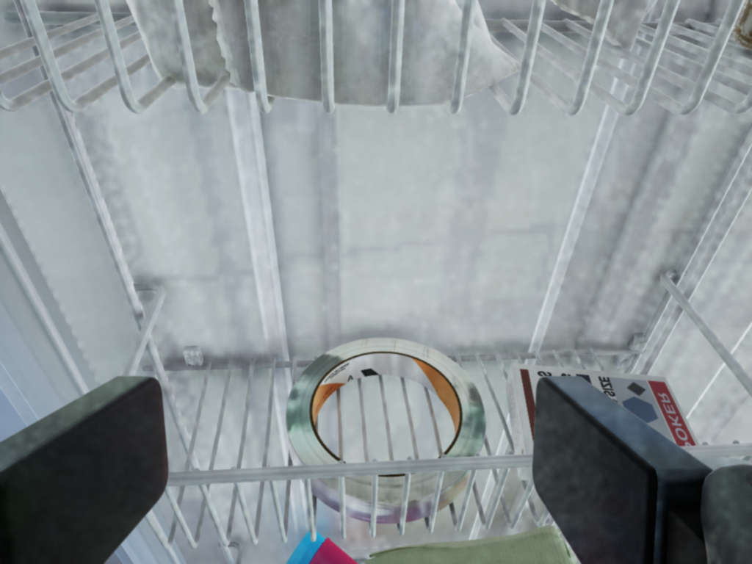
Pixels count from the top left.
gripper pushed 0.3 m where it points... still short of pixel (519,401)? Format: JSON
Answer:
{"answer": false}
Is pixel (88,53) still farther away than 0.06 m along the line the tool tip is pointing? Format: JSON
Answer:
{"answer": true}
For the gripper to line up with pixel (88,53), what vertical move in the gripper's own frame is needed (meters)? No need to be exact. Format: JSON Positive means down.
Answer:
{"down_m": -0.11}
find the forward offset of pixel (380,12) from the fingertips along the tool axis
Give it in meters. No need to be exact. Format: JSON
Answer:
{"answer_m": 0.01}
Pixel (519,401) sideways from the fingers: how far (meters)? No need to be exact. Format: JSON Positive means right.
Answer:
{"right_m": 0.08}
